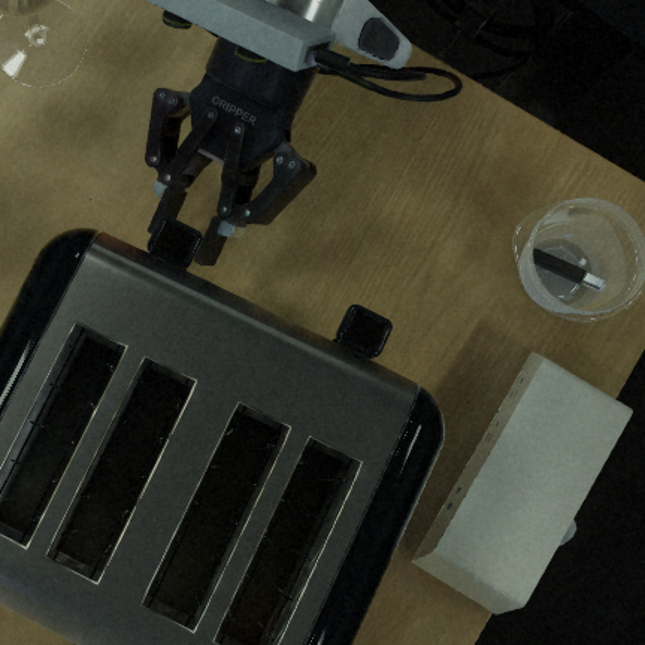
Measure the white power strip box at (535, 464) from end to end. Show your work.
Real size ≈ 18.3 cm
Opposite edges: (461, 594), (584, 380)
Size in pixels = √((584 − 461)² + (594 − 380)²) = 247 px
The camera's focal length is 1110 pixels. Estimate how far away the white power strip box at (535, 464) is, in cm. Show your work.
Distance = focal length × real size / size in pixels = 1110 × 18.3 / 247 = 82.2 cm
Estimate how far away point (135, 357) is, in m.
0.686
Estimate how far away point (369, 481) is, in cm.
67.6
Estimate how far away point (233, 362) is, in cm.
68.6
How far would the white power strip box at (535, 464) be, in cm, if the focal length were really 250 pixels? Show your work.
Distance = focal length × real size / size in pixels = 250 × 18.3 / 247 = 18.5 cm
